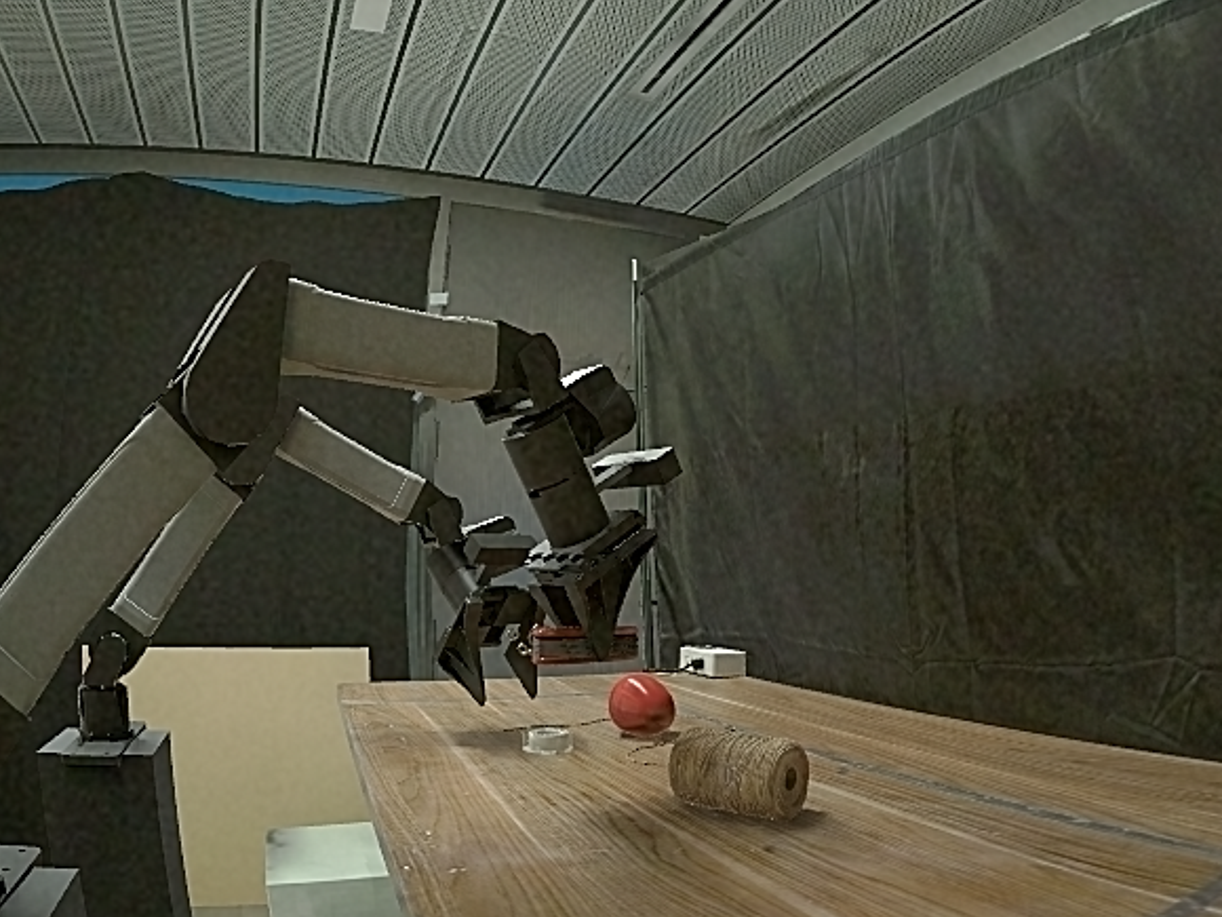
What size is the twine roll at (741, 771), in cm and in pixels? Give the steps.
Actual span ≈ 11.6 cm
Edges: (670, 759), (808, 784)
Span in the image = √((808 - 670)² + (784 - 759)²) = 140 px
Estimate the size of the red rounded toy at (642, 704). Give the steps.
Actual span ≈ 7.8 cm
Edges: (609, 704), (673, 704)
Span in the image = 673 - 609 = 64 px
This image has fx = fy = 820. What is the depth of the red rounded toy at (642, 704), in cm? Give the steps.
Depth = focal length · actual span / span in the image = 820 · 7.8 / 64 = 99.9 cm
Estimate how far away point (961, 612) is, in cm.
103.2
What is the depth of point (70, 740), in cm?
71.2
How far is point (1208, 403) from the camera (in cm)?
75.8
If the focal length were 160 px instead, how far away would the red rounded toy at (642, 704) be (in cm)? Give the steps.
Depth = focal length · actual span / span in the image = 160 · 7.8 / 64 = 19.5 cm
